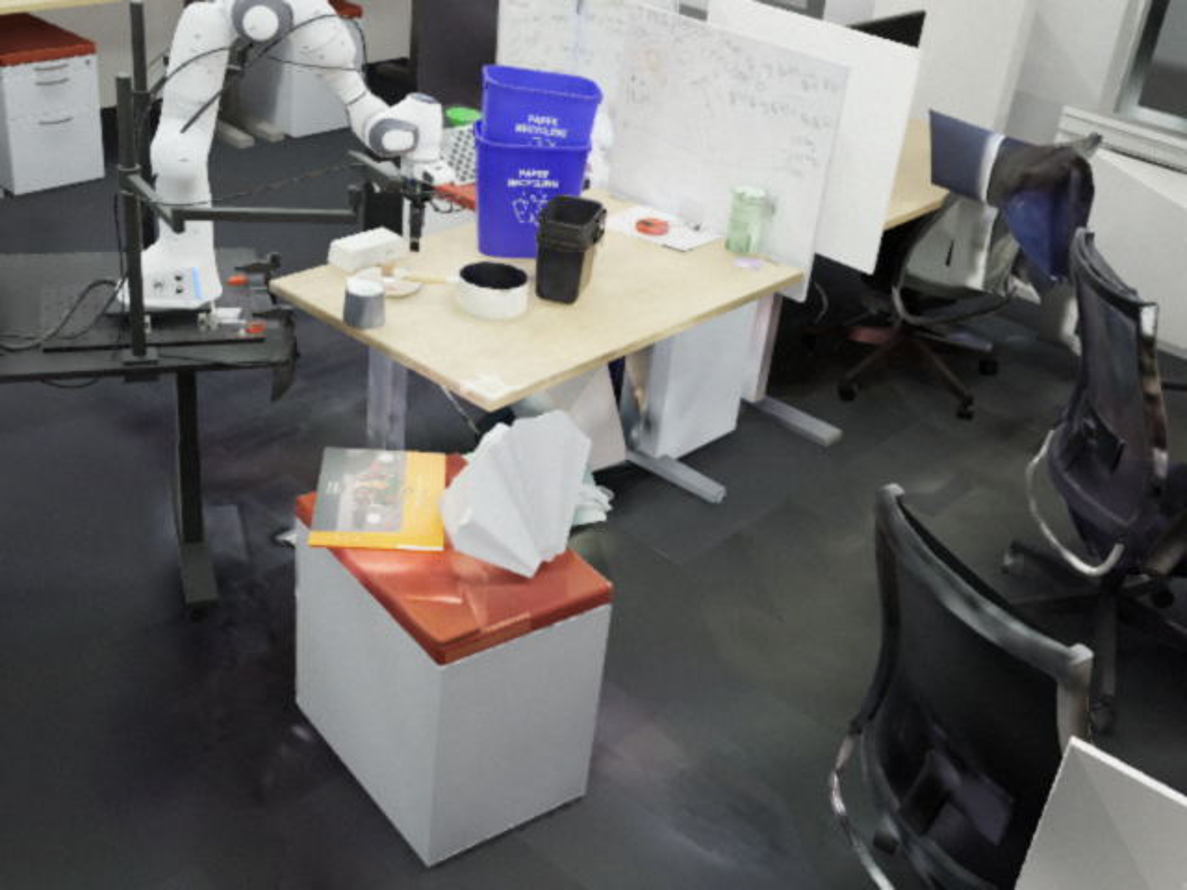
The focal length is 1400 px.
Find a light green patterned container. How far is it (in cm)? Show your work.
Location: (746, 214)
Edge pixels: (740, 255), (749, 185)
Size in pixels = √((749 − 740)² + (255 − 185)²) = 71 px
True size ≈ 18.5 cm
Distance from the camera = focal length × true size ÷ size in pixels = 1400 × 18.5 ÷ 71 = 364.8 cm
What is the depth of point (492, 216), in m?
3.477
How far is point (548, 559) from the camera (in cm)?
271.6
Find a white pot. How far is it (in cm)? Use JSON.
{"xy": [481, 299], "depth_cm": 319.4}
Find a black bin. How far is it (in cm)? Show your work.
Location: (587, 214)
Edge pixels: (538, 213), (604, 226)
Size in pixels = √((604 − 538)² + (226 − 213)²) = 67 px
True size ≈ 15.7 cm
Distance from the camera = focal length × true size ÷ size in pixels = 1400 × 15.7 ÷ 67 = 328.1 cm
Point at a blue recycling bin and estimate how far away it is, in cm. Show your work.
Location: (561, 108)
Edge pixels: (482, 103), (597, 109)
Size in pixels = √((597 − 482)² + (109 − 103)²) = 115 px
True size ≈ 27.5 cm
Distance from the camera = focal length × true size ÷ size in pixels = 1400 × 27.5 ÷ 115 = 334.8 cm
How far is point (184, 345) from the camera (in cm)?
300.6
